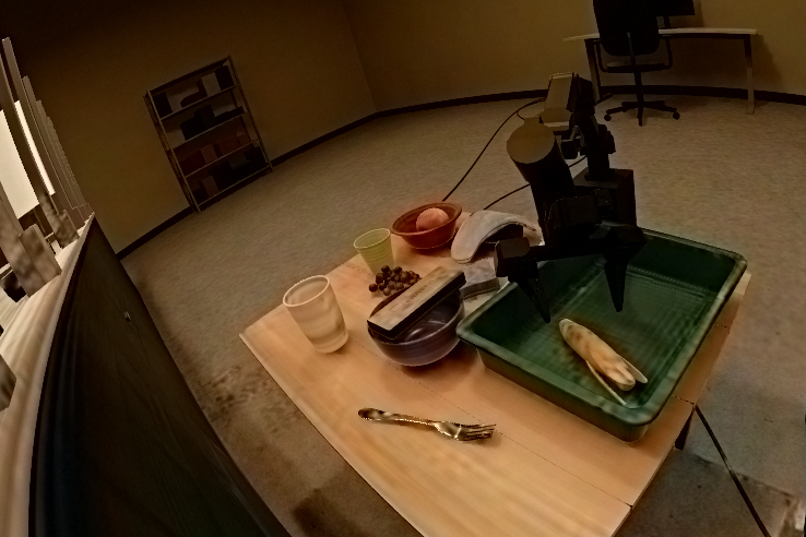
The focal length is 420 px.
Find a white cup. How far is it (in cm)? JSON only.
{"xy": [312, 309], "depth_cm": 62.9}
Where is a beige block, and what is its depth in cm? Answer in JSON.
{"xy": [400, 315], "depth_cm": 55.8}
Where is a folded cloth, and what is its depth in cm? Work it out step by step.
Position in the image: (469, 243)
Edges: (451, 246), (519, 216)
Size in the image = sqrt((519 - 451)**2 + (246 - 216)**2) = 74 px
True size ~ 14.9 cm
Distance = focal length * true size / size in the image = 420 * 14.9 / 74 = 84.6 cm
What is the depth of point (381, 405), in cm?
55.8
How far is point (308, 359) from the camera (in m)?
0.688
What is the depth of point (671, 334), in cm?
51.4
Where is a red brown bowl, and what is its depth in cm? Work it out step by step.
Position in the image: (454, 211)
Edges: (399, 235), (459, 215)
Size in the image = sqrt((459 - 399)**2 + (235 - 215)**2) = 63 px
True size ~ 13.0 cm
Distance = focal length * true size / size in the image = 420 * 13.0 / 63 = 86.7 cm
